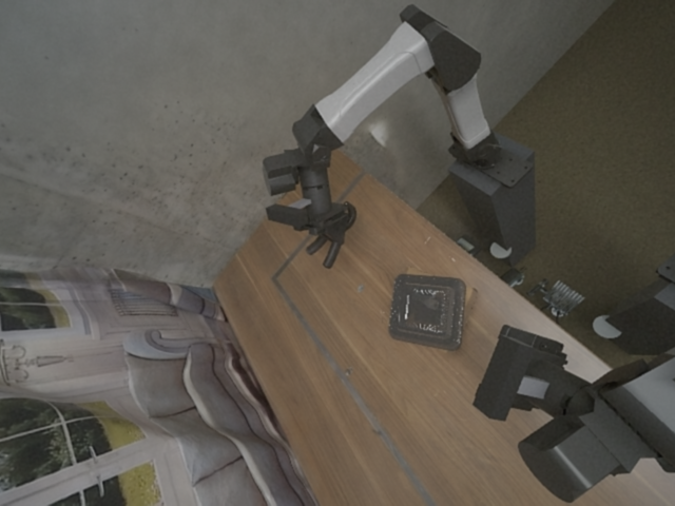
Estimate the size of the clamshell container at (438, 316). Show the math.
Real size ≈ 15.0 cm
Edges: (391, 307), (463, 317)
Size in the image = √((463 - 391)² + (317 - 307)²) = 73 px
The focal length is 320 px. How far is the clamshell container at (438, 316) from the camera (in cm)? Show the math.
Depth = focal length × real size / size in the image = 320 × 15.0 / 73 = 65.8 cm
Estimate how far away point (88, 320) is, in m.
0.80
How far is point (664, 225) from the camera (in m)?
1.24
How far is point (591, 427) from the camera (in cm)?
29.9
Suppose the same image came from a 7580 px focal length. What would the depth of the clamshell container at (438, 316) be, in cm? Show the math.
Depth = focal length × real size / size in the image = 7580 × 15.0 / 73 = 1557.5 cm
